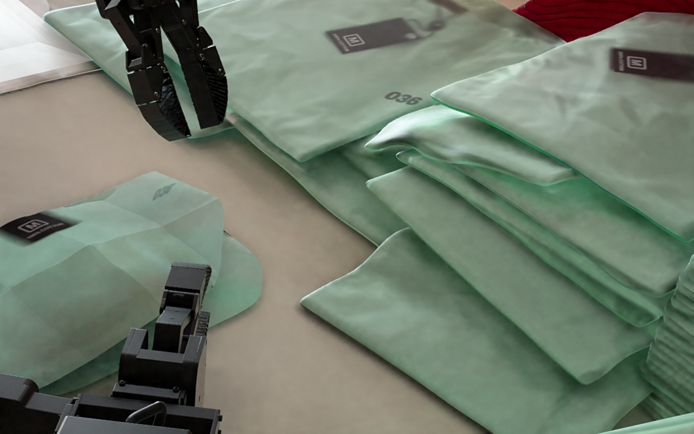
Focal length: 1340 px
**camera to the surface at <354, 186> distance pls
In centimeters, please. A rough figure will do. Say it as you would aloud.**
one hundred thirty-one centimetres

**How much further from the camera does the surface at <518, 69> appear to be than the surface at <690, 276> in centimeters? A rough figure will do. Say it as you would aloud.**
twenty-five centimetres

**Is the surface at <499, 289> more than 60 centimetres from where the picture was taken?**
yes

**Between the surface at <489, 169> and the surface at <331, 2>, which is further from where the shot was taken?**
the surface at <331, 2>

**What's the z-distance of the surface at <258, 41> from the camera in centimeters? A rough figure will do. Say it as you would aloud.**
one hundred forty-four centimetres

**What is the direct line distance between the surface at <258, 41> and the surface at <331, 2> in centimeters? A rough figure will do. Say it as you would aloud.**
twelve centimetres

